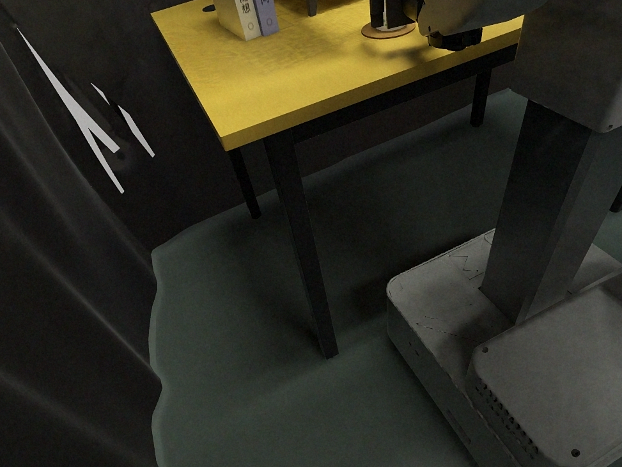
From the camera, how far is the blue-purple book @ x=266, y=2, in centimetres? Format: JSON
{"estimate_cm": 77.8}

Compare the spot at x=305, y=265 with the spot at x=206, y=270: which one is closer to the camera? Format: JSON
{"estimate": "spot at x=305, y=265"}

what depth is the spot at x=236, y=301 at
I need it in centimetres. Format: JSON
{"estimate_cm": 130.0}

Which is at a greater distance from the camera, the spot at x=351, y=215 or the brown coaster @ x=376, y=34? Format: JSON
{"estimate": "spot at x=351, y=215"}

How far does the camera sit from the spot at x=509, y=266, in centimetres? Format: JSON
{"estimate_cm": 77.4}

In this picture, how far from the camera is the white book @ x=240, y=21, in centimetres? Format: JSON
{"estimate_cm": 78.9}

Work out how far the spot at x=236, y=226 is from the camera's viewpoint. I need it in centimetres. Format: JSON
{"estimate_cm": 155.8}

